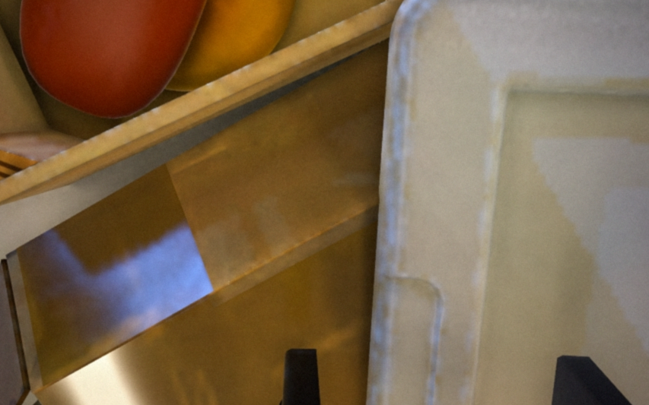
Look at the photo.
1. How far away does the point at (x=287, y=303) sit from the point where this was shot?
0.189 m
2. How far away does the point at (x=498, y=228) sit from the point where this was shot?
0.183 m
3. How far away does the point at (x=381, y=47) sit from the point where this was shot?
0.202 m
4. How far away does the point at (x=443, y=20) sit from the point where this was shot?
0.163 m
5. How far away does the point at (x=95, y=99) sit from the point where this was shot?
0.216 m
